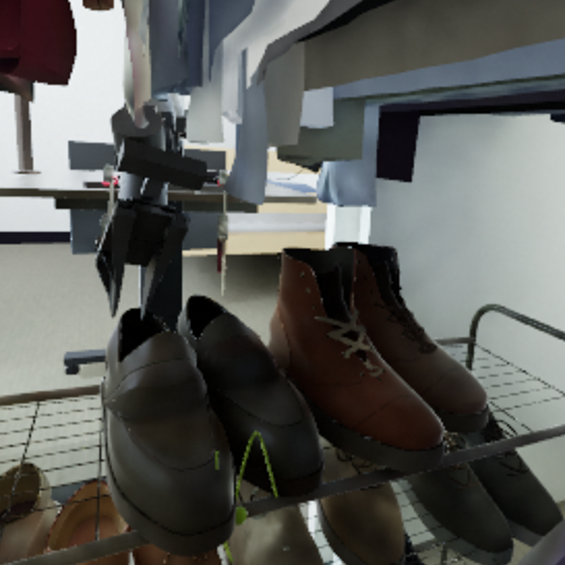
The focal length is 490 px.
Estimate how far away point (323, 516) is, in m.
0.63
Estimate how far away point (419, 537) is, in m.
1.03
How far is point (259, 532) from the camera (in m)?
0.55
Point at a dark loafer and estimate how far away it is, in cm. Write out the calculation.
Position in the image: (154, 419)
Endpoints: (103, 438), (222, 426)
Size in the image = sqrt((222 - 103)**2 + (438 - 426)**2) = 120 px
True size ~ 11.0 cm
Depth = focal length * true size / size in the image = 490 * 11.0 / 120 = 44.9 cm
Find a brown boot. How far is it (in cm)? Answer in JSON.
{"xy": [309, 334], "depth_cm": 55.5}
